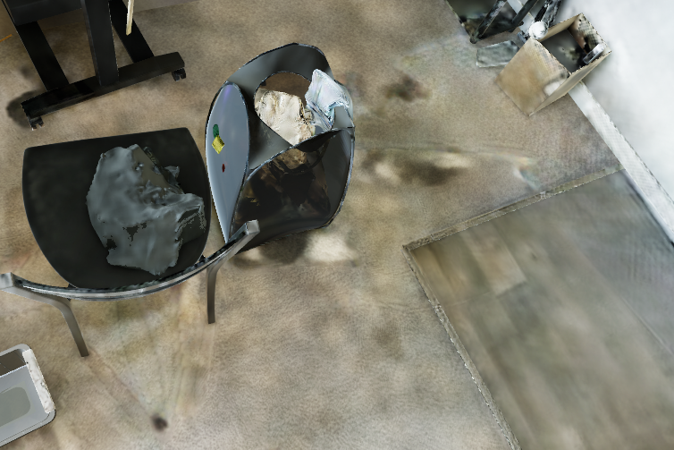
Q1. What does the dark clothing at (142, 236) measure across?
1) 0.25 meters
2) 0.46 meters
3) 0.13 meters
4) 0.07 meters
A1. 1) 0.25 meters

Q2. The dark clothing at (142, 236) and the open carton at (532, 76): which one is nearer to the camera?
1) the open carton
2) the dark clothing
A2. 2) the dark clothing

